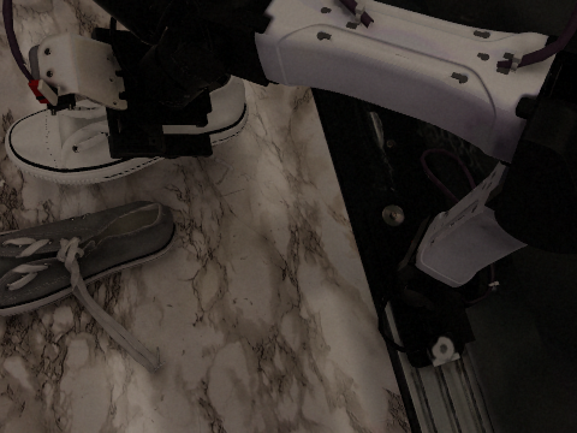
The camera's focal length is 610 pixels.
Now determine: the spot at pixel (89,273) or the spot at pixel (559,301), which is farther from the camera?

The spot at pixel (559,301) is deeper.

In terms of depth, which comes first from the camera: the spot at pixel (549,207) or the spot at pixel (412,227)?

Looks like the spot at pixel (549,207).

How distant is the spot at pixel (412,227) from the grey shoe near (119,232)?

Close to 362 mm.

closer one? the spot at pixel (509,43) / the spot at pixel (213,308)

It's the spot at pixel (509,43).

